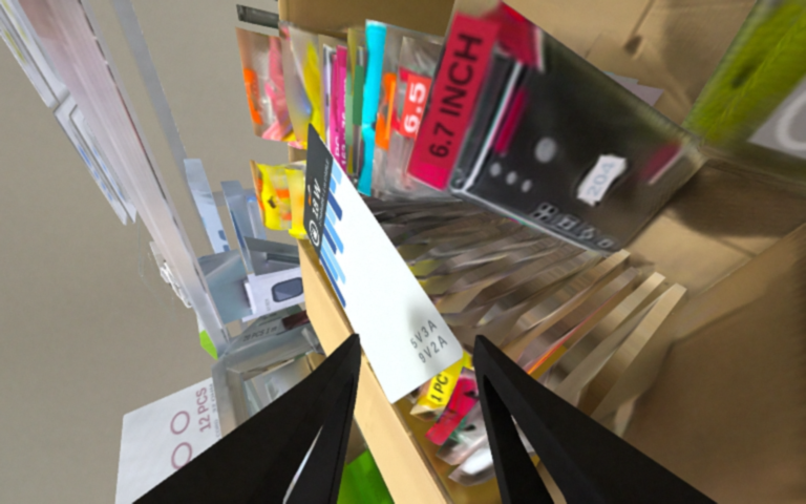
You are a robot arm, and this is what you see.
1. If I want the fingers aimed exactly at the small yellow packet @ (272, 209), how do I shift them without going forward? Answer in a sentence.
Move 0.152 m left and 0.011 m up to align with the small yellow packet @ (272, 209).
2. Work out how far the gripper fingertips are from pixel (520, 292). Answer in a sentence.
Distance is 0.087 m.
3. In the end effector's frame, what displacement reaches pixel (747, 160)? Answer in a sentence.
That's 0.180 m right, 0.070 m up and 0.070 m forward.
4. In a straight line, how far is pixel (360, 277) from the fingertips? Answer in a sentence.
Pixel (360, 277) is 0.076 m away.
5. Let me know the depth of the small yellow packet @ (272, 209). Tell me briefly.
Estimated at 0.266 m.
